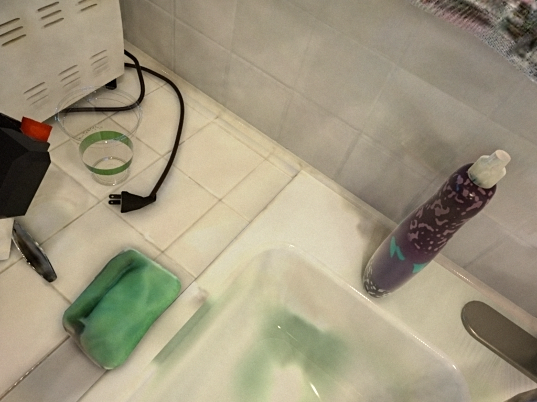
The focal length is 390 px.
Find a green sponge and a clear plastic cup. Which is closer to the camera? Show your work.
Green sponge: at (137, 297), depth ~ 43.9 cm
Clear plastic cup: at (95, 140), depth ~ 52.8 cm
Depths: 43.9 < 52.8
Closer to the camera: green sponge
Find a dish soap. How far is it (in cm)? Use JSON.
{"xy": [475, 177], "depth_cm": 36.2}
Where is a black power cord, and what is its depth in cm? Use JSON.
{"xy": [132, 203], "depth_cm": 50.2}
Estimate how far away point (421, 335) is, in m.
0.498
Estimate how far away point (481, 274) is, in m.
0.545
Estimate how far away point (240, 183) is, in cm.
58.0
